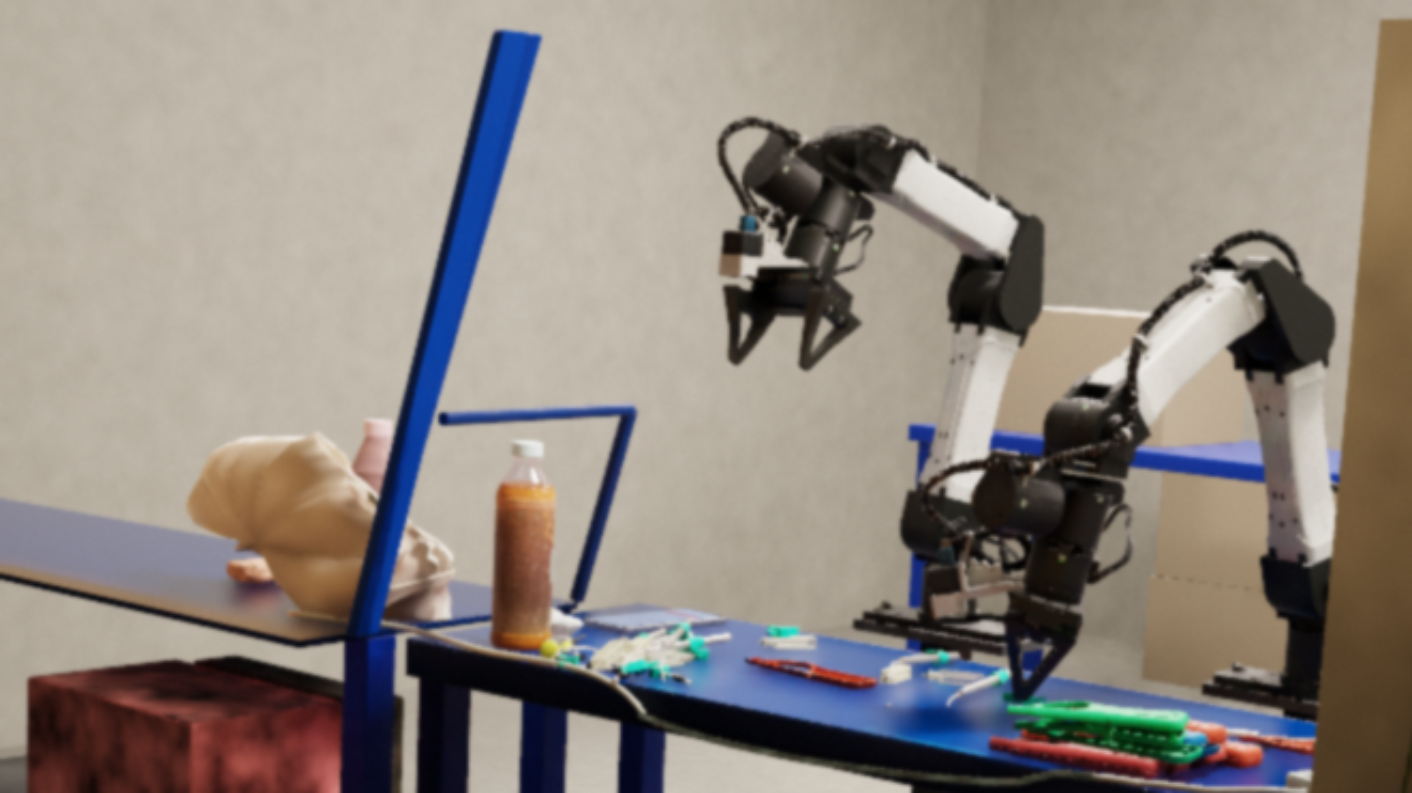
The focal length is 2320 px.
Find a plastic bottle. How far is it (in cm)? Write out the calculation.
Pixel: (529, 627)
Edges: (520, 649), (526, 457)
Apparent size = sqrt((526 - 520)^2 + (649 - 457)^2) = 192 px
True size ≈ 19.5 cm
Depth = focal length * true size / apparent size = 2320 * 19.5 / 192 = 235.6 cm
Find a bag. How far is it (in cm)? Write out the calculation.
Pixel: (264, 477)
Edges: (263, 555), (346, 455)
Apparent size = sqrt((346 - 263)^2 + (555 - 455)^2) = 130 px
True size ≈ 14.9 cm
Depth = focal length * true size / apparent size = 2320 * 14.9 / 130 = 265.9 cm
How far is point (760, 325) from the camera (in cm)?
244.9
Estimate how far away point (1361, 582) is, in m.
1.630
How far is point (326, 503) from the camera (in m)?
2.487
